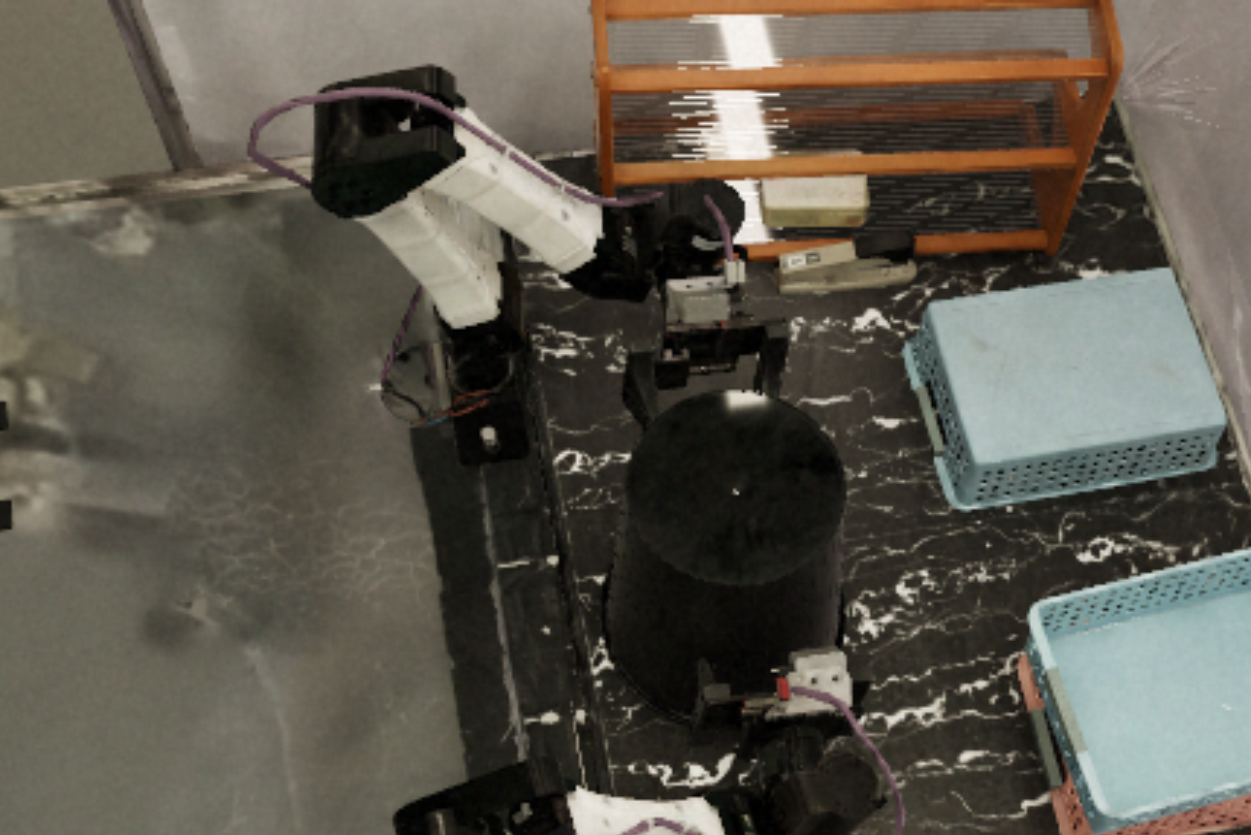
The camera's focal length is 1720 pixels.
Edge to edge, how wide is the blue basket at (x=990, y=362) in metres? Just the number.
0.30
